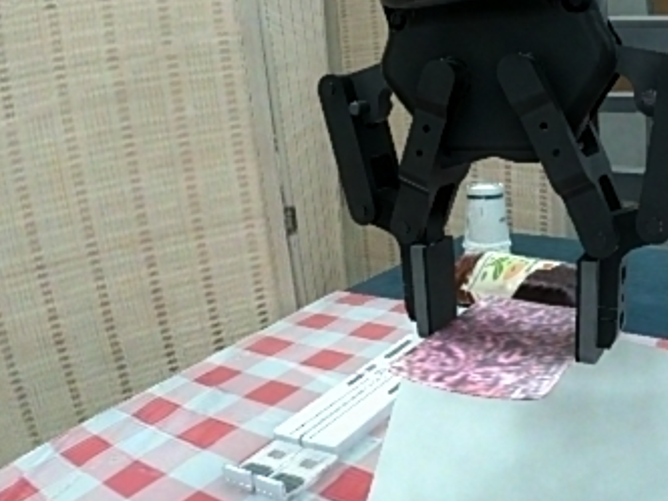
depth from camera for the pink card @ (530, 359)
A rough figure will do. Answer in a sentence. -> It's about 21cm away.
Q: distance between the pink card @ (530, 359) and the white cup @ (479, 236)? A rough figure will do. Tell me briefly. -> Just about 72cm.
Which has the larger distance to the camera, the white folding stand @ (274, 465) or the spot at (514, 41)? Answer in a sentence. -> It's the white folding stand @ (274, 465).
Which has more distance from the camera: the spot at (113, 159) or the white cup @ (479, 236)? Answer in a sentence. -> The white cup @ (479, 236), it's more distant.
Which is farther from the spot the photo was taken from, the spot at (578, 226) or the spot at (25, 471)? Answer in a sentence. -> That's the spot at (25, 471).
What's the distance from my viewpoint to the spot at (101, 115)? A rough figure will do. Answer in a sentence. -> It's about 70cm away.
